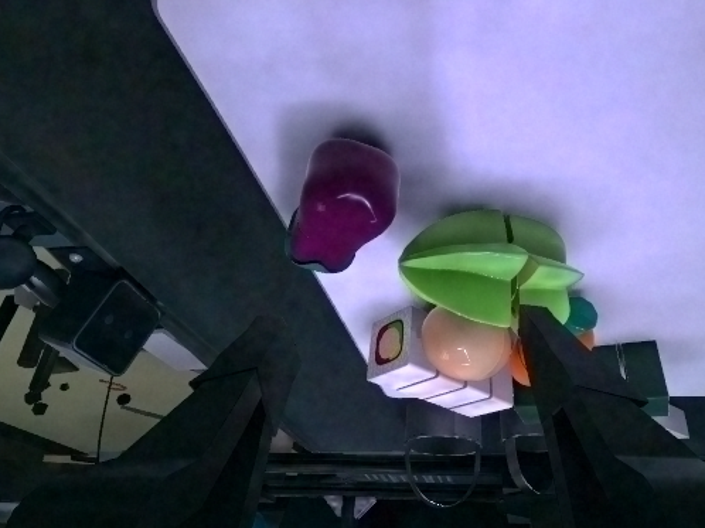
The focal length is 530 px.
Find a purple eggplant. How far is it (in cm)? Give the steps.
Location: (351, 211)
Edge pixels: (300, 195), (391, 223)
Size in the image = √((391 - 300)² + (223 - 195)²) = 95 px
Actual size ≈ 3.4 cm
Depth = focal length · actual size / size in the image = 530 · 3.4 / 95 = 19.0 cm
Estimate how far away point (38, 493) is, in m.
0.086
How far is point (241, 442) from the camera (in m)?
0.130
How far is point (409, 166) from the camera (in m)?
0.211
